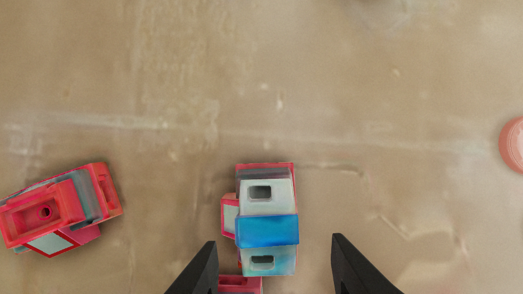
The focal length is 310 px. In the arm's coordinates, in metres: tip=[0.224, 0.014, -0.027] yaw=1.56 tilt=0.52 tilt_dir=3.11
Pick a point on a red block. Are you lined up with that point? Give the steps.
Red block: at (32, 219)
Where the gripper would land: (273, 245)
Gap right in the picture ≈ -0.111 m
Gap up in the picture ≈ 0.008 m
Picture right, in the arm's axes = (cos(yaw), sin(yaw)) = (cos(1.56), sin(1.56)) = (0.011, 1.000)
Picture up, in the arm's axes = (-sin(yaw), cos(yaw)) = (-1.000, 0.011)
Move = gap right * picture right + gap up * picture up = -0.111 * (0.011, 1.000) + 0.008 * (-1.000, 0.011) = (-0.009, -0.111) m
Goal = tip + move = (0.224, 0.014) + (-0.009, -0.111) = (0.215, -0.097) m
Distance to move = sqrt((-0.009)^2 + (-0.111)^2) = 0.111 m
Lined up (within 0.02 m)? 0.111 >= 0.02, so no
